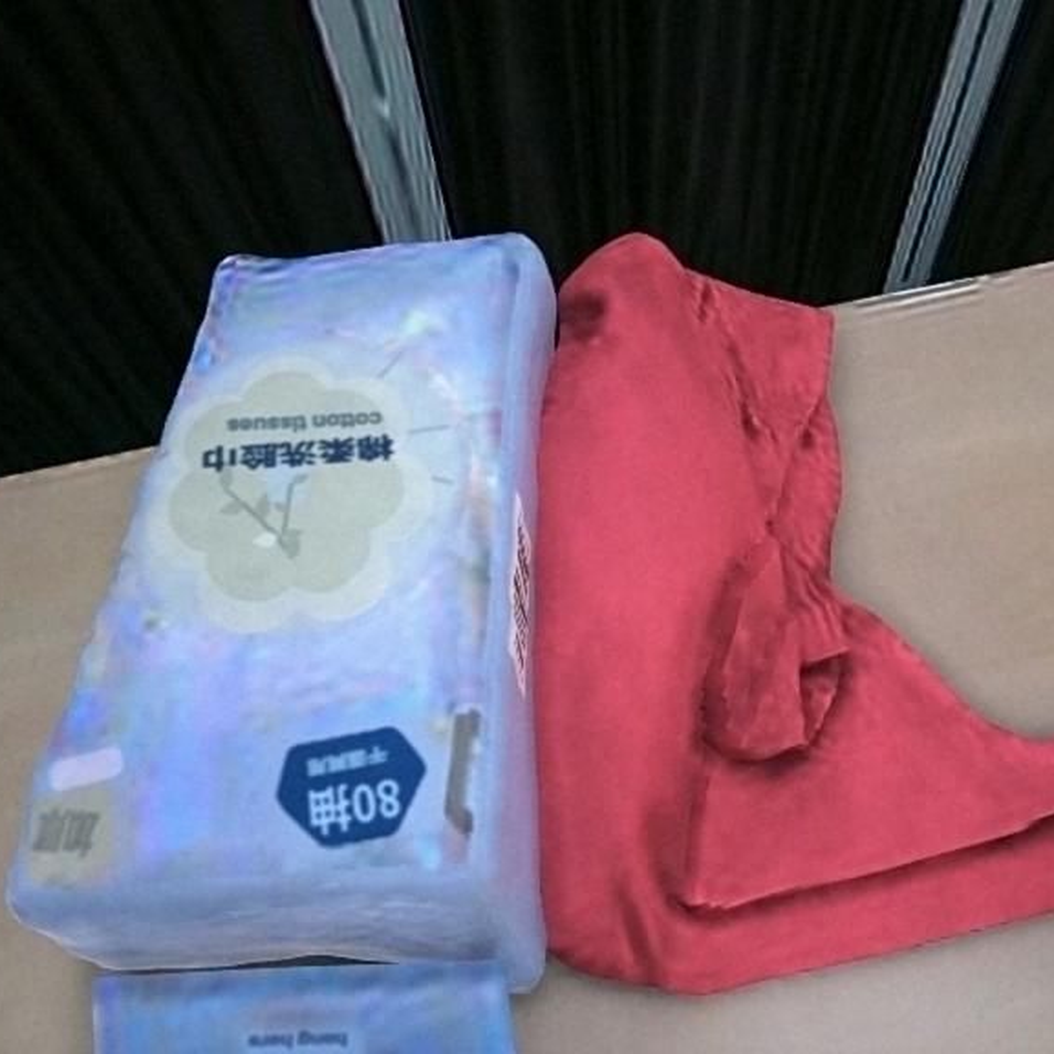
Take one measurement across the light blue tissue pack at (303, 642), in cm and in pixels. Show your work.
Real span ≈ 11.0 cm
Edge pixels: (89, 640), (532, 646)
Span in pixels = √((532 - 89)² + (646 - 640)²) = 443 px
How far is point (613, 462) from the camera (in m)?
0.280
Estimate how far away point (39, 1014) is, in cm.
25.3
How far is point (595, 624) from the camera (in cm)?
26.8
